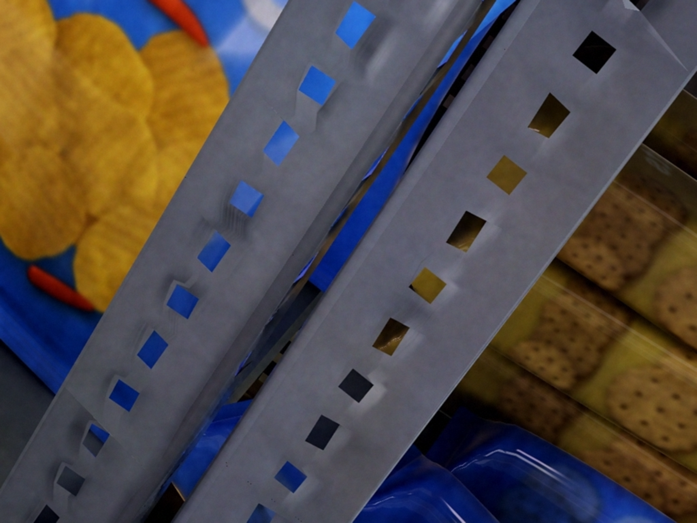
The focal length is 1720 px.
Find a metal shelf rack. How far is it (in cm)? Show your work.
Position in the image: (507, 270)
Endpoints: (375, 216), (508, 318)
Apparent size = sqrt((508 - 375)^2 + (318 - 216)^2) = 168 px
Actual size: about 4.0 cm
Distance = focal length * actual size / apparent size = 1720 * 4.0 / 168 = 41.0 cm
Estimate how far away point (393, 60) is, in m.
0.391
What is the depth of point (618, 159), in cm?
38.7
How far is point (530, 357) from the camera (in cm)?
65.7
